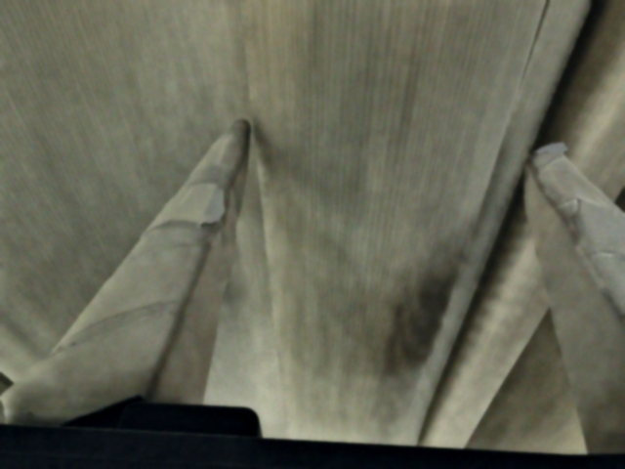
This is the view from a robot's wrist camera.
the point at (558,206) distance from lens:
0.100 m
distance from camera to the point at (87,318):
0.075 m
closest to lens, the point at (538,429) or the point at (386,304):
the point at (386,304)
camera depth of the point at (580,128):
0.149 m
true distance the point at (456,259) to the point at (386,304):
0.023 m
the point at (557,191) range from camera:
0.103 m
